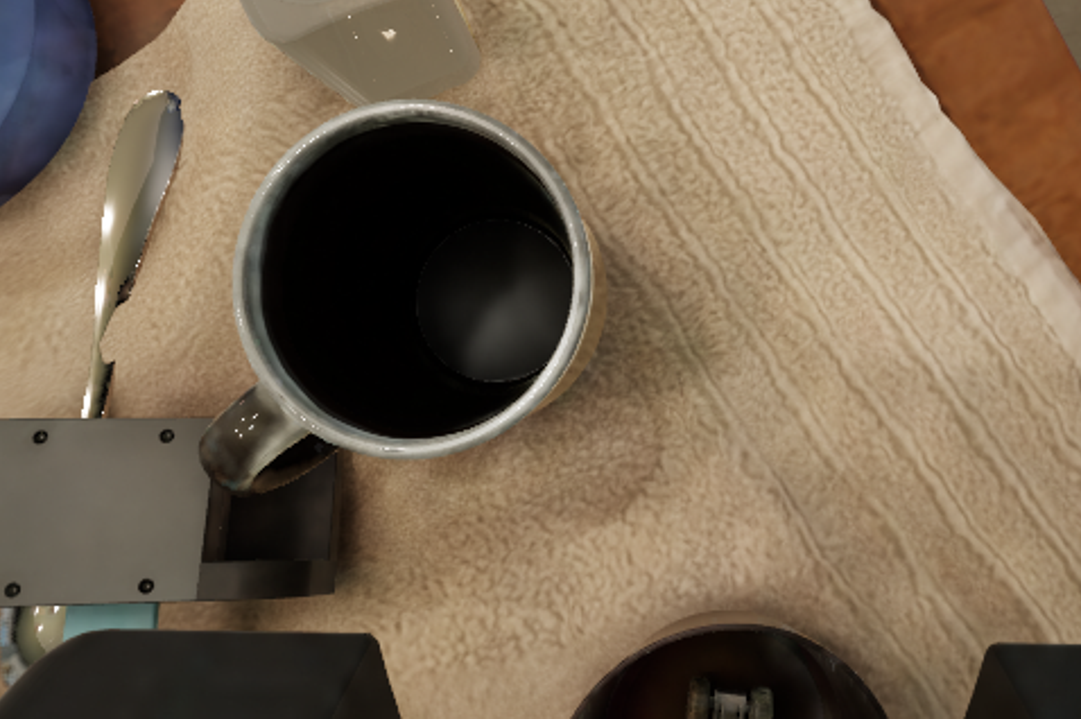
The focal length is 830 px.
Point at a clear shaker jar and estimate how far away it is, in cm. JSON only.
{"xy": [360, 41], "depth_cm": 19.9}
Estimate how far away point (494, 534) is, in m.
0.248
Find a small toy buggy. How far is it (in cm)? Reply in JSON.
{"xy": [765, 708], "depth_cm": 23.3}
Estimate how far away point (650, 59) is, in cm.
25.5
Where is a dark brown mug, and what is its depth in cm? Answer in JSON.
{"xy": [444, 322], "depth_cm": 25.1}
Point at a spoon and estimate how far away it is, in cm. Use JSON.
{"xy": [139, 191], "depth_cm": 25.7}
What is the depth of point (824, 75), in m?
0.254
